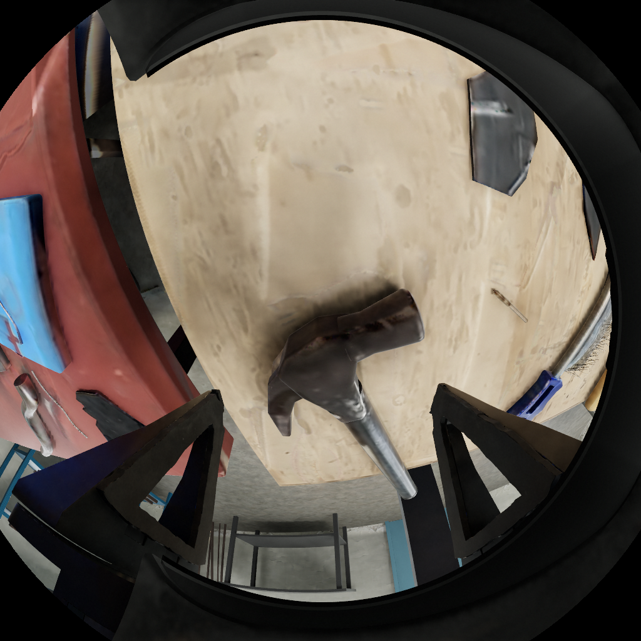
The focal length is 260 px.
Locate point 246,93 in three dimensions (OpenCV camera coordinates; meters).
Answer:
(-0.035, -0.108, 0.089)

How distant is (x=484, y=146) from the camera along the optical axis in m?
0.098

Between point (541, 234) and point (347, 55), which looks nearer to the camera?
point (347, 55)

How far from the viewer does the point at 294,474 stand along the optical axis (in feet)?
0.800

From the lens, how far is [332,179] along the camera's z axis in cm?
11.3

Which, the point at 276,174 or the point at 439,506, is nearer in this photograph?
the point at 276,174

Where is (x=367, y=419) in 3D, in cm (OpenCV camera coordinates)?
(3.1, 6.4, 16.1)

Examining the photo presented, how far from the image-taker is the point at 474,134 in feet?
0.314

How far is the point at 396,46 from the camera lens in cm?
7.5

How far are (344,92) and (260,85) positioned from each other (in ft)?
0.132

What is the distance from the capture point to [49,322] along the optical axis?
4.45 inches

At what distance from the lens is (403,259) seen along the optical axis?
0.134 meters

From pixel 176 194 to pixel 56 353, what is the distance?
0.490ft

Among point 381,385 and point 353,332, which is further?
point 381,385

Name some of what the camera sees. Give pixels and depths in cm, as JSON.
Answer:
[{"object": "bent metal pipe", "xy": [46, 439], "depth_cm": 20.2}, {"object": "black scrap", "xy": [97, 405], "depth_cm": 16.4}, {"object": "wire brush", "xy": [542, 395], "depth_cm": 18.9}]

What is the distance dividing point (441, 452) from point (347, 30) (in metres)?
0.193

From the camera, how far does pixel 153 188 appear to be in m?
0.109

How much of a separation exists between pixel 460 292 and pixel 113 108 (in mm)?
1104
